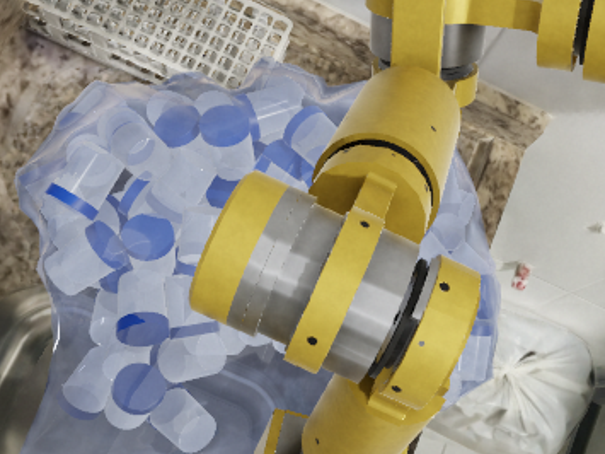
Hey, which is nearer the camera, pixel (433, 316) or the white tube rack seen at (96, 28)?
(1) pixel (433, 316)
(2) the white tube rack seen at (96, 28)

(1)

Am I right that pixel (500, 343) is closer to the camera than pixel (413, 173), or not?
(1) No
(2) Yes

(1)

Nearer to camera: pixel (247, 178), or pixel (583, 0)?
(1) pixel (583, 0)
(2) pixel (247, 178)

(2)

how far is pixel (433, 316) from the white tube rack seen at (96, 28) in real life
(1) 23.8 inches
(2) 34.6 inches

(1)

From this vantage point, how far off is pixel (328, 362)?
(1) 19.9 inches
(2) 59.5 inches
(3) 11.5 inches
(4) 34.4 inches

(3)

